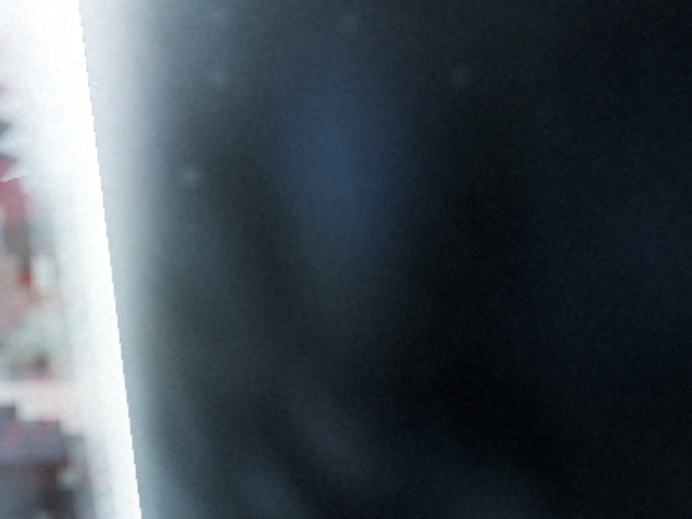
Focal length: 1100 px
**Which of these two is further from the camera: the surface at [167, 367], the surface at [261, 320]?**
Probably the surface at [167, 367].

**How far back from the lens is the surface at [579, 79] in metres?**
0.668 metres or so.

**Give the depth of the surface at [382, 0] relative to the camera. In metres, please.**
The depth is 0.793 metres.

